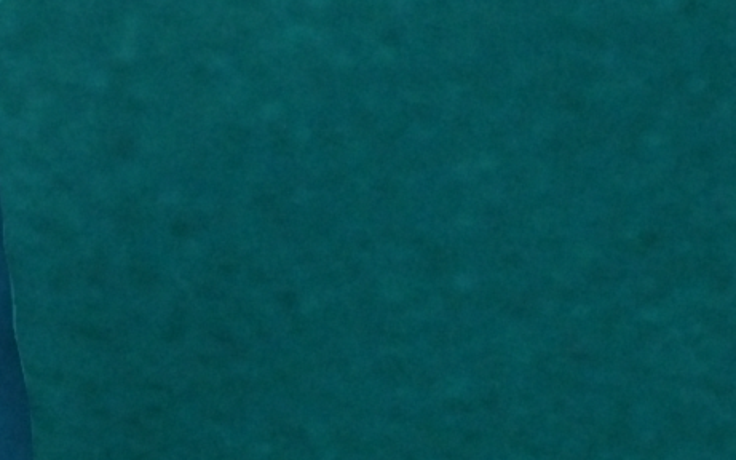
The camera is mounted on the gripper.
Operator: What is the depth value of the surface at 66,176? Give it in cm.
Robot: Looks like 12.8 cm.
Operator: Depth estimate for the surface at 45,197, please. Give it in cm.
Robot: Its depth is about 12.9 cm.
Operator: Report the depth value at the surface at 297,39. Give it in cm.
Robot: I'd estimate 12.0 cm.
